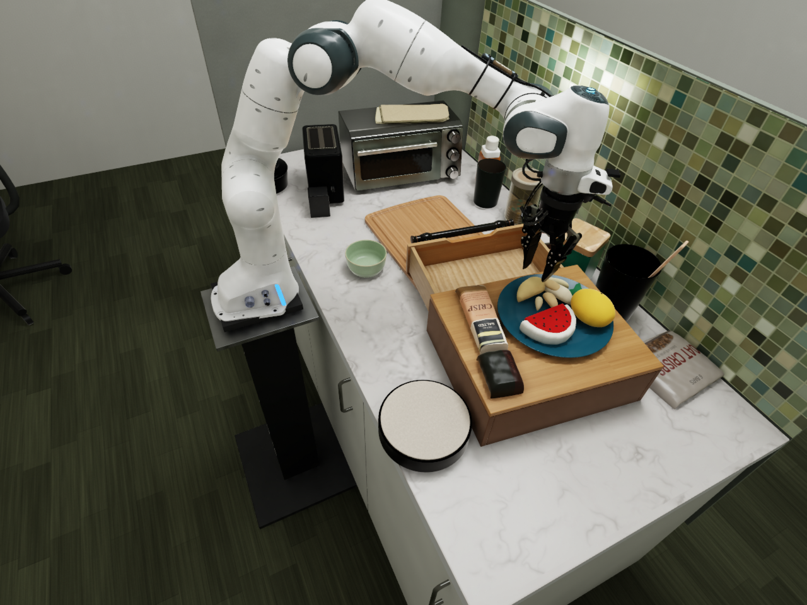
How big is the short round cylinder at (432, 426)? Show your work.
Actual size ≈ 19.0 cm
Endpoints: (378, 426), (472, 426)
Size in the image = 472 − 378 = 94 px
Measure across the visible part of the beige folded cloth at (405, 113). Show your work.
Actual size ≈ 24.5 cm
Endpoints: (375, 114), (448, 113)
Size in the image = √((448 − 375)² + (114 − 113)²) = 73 px
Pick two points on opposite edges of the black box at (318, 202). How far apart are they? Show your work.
Actual size ≈ 9.5 cm
Endpoints: (317, 186), (320, 217)
Size in the image = √((320 − 317)² + (217 − 186)²) = 31 px
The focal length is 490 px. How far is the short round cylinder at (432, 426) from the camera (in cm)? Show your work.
Depth = focal length × actual size ÷ size in the image = 490 × 19.0 ÷ 94 = 99.0 cm
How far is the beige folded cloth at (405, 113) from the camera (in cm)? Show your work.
Depth = focal length × actual size ÷ size in the image = 490 × 24.5 ÷ 73 = 164.5 cm
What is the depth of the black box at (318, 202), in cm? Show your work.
Depth = focal length × actual size ÷ size in the image = 490 × 9.5 ÷ 31 = 150.2 cm
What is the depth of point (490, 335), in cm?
101.4
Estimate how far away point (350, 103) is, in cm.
182.7
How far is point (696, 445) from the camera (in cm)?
103.4
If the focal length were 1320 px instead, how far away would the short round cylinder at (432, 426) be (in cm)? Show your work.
Depth = focal length × actual size ÷ size in the image = 1320 × 19.0 ÷ 94 = 266.8 cm
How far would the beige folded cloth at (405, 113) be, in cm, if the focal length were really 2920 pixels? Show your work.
Depth = focal length × actual size ÷ size in the image = 2920 × 24.5 ÷ 73 = 980.0 cm
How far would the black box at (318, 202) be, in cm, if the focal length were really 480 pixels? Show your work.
Depth = focal length × actual size ÷ size in the image = 480 × 9.5 ÷ 31 = 147.1 cm
